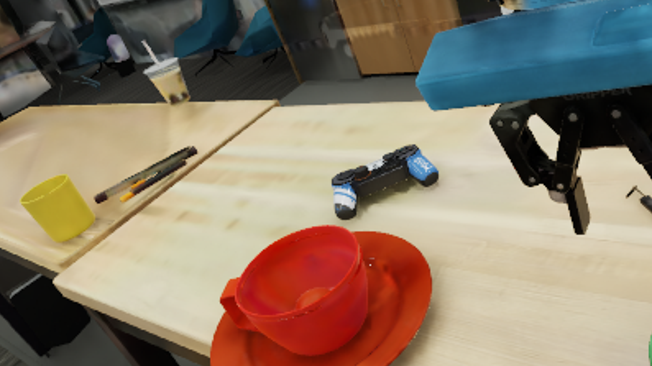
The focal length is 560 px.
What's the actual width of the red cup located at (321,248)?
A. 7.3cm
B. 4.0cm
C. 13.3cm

C. 13.3cm

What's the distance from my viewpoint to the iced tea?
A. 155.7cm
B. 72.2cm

A. 155.7cm

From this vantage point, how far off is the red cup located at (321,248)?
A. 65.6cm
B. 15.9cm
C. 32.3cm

A. 65.6cm

